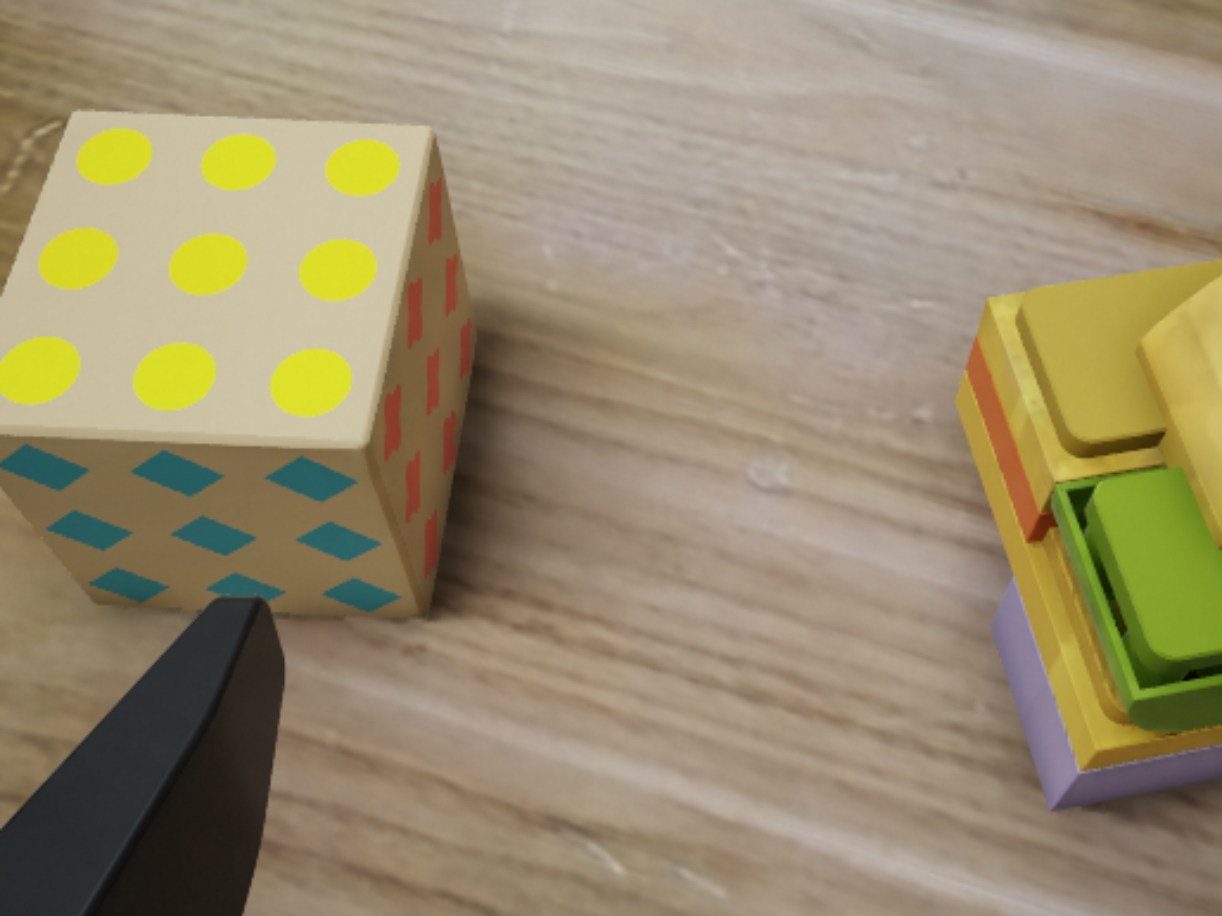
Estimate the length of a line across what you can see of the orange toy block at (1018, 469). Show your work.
True size ≈ 3.3 cm
Edges: (973, 343), (1043, 539)
Apparent size = √((1043 - 973)² + (539 - 343)²) = 208 px
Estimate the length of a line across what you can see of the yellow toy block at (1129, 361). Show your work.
True size ≈ 3.0 cm
Edges: (1110, 275), (1153, 467)
Apparent size = √((1153 - 1110)² + (467 - 275)²) = 197 px
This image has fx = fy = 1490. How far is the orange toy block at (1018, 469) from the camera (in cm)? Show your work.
Distance from the camera = focal length · true size / apparent size = 1490 · 3.3 / 208 = 23.6 cm
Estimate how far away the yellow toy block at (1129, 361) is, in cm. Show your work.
Distance from the camera = focal length · true size / apparent size = 1490 · 3.0 / 197 = 22.7 cm
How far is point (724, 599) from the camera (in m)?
0.248
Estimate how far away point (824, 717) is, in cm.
23.7
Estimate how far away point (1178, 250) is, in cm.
28.9
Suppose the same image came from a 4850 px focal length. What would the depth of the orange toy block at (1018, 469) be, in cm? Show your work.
Distance from the camera = focal length · true size / apparent size = 4850 · 3.3 / 208 = 76.9 cm
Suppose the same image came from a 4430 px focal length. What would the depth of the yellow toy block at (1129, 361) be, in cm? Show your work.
Distance from the camera = focal length · true size / apparent size = 4430 · 3.0 / 197 = 67.5 cm
